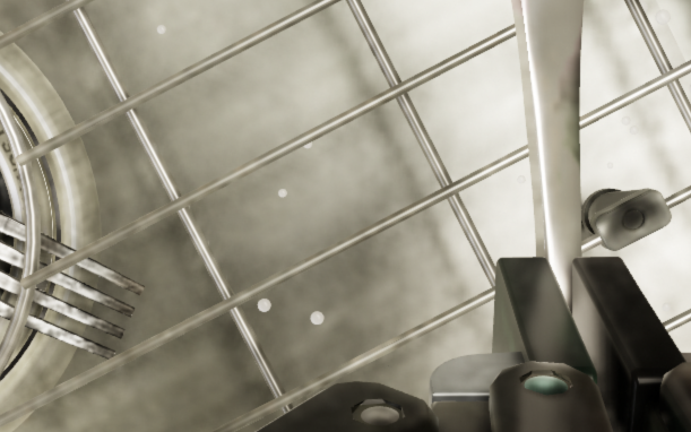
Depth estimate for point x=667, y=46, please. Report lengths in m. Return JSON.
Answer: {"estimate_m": 0.308}
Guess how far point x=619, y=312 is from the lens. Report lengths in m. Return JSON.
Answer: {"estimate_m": 0.149}
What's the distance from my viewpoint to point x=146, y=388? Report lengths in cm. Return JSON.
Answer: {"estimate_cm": 32.1}
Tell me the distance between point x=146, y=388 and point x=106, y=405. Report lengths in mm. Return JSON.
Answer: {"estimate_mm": 12}
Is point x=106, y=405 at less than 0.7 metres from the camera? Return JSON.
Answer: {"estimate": true}
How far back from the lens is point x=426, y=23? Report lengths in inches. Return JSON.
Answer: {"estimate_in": 12.2}
